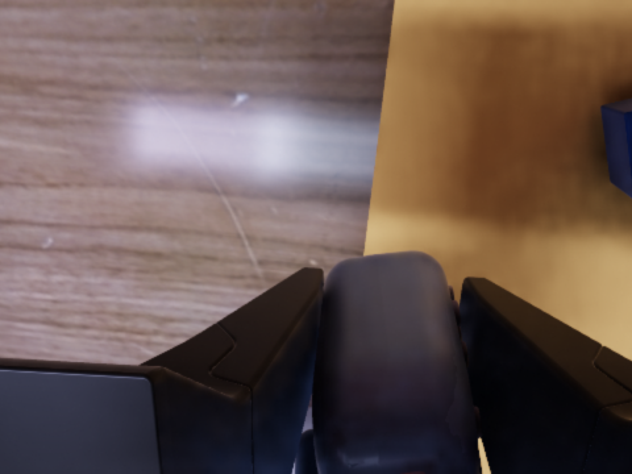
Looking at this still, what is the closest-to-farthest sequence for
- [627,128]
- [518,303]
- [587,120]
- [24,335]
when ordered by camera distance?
1. [518,303]
2. [627,128]
3. [587,120]
4. [24,335]

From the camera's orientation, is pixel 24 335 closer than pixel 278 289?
No

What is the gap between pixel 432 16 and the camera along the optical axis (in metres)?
0.169

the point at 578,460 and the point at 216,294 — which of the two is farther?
the point at 216,294

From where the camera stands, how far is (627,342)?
18.7 centimetres

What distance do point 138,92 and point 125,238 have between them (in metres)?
0.056

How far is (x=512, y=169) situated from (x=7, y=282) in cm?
20.6

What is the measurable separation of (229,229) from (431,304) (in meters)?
0.125

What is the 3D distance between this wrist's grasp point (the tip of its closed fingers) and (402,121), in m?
0.087

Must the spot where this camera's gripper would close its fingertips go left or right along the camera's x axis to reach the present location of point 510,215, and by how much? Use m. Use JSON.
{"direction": "right", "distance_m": 0.052}

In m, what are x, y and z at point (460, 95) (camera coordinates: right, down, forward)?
(0.046, -0.045, 0.174)

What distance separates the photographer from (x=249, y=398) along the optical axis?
0.194ft

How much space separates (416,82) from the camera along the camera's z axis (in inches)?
6.92

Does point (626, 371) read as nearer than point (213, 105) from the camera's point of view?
Yes

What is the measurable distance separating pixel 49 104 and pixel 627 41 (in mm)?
196

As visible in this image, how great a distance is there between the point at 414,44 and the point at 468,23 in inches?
0.68

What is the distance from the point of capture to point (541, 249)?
18.3cm

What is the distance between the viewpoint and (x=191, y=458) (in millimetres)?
45

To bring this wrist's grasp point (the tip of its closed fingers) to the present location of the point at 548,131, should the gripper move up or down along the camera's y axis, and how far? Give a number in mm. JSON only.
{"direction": "up", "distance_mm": 46}

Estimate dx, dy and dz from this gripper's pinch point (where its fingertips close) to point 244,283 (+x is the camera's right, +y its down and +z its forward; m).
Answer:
(-0.041, 0.006, 0.103)

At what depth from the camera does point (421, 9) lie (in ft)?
0.553

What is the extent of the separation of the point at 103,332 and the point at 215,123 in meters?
0.103

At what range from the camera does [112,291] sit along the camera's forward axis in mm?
228

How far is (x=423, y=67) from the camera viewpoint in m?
0.174

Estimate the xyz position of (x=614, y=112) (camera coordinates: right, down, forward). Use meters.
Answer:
(0.084, -0.035, 0.151)

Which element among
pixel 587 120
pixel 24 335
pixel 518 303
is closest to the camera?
pixel 518 303

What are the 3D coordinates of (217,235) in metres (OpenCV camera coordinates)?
(-0.037, -0.001, 0.210)
